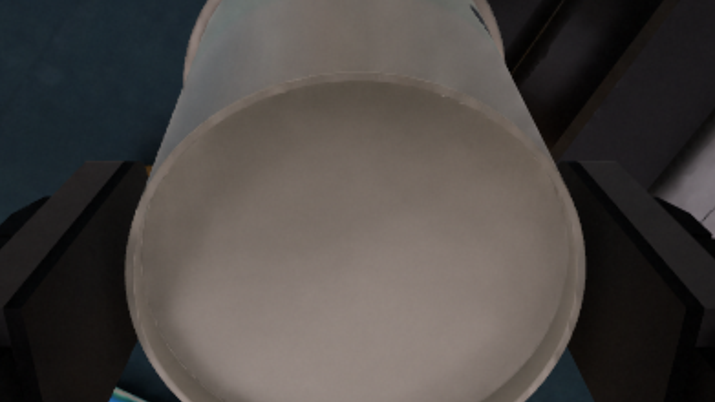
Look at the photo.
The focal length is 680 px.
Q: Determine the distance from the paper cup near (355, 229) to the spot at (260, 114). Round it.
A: 2 cm
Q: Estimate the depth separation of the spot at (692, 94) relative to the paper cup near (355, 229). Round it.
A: 11 cm
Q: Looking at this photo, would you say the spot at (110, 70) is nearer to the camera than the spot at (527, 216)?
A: no
